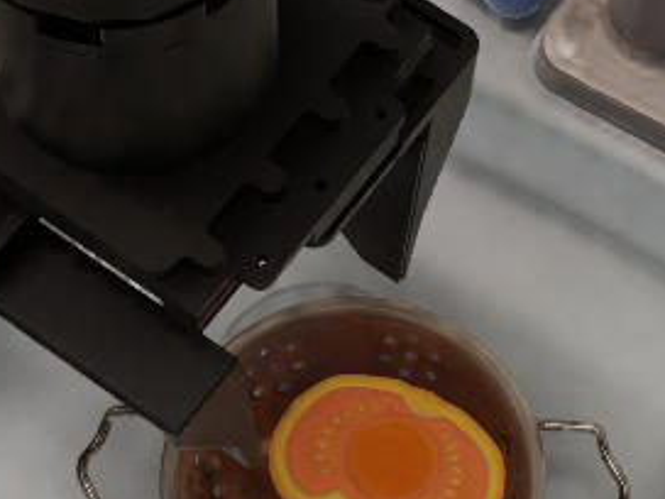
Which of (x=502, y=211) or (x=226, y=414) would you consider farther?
(x=502, y=211)

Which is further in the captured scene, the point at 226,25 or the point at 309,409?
the point at 309,409

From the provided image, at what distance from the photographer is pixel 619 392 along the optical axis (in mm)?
538

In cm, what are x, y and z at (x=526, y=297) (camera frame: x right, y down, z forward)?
(5.7, 1.4, 55.0)

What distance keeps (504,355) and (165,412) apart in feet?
0.623

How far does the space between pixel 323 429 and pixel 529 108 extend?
0.104 m

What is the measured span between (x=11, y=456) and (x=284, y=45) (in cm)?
20.0

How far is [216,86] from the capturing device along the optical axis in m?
0.349

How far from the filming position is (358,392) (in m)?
0.499

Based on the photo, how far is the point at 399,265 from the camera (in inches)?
18.12

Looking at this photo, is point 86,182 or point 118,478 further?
point 118,478

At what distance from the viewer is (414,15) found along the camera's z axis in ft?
1.334

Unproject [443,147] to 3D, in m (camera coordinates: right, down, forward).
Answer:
(0.025, -0.023, 0.425)

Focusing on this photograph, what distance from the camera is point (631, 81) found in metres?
0.501

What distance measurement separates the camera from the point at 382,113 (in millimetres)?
383

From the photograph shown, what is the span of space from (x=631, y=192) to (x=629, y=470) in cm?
8.0

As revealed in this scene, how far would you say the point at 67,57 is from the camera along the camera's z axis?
1.080ft
